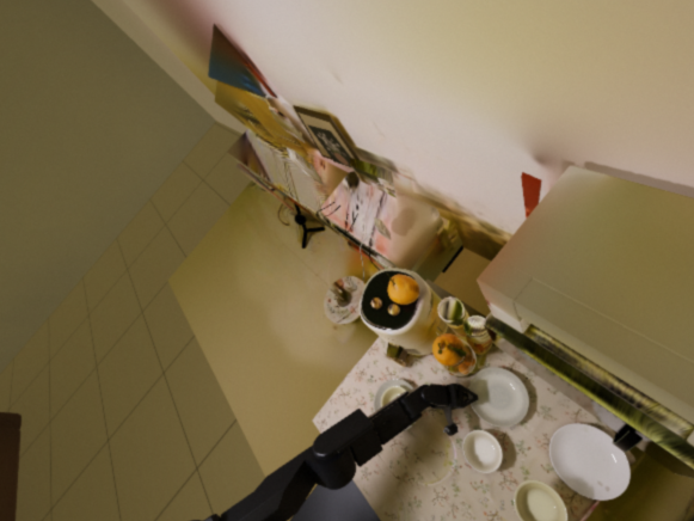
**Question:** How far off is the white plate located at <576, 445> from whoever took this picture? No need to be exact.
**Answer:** 35 inches

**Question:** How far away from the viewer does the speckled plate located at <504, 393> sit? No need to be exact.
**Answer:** 40 inches

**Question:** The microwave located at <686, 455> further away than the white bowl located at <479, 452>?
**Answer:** No

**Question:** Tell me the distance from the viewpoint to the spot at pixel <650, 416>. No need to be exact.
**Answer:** 23 inches

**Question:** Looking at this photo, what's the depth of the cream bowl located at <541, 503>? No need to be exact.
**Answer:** 32 inches

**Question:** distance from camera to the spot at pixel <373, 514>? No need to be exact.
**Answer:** 43 inches

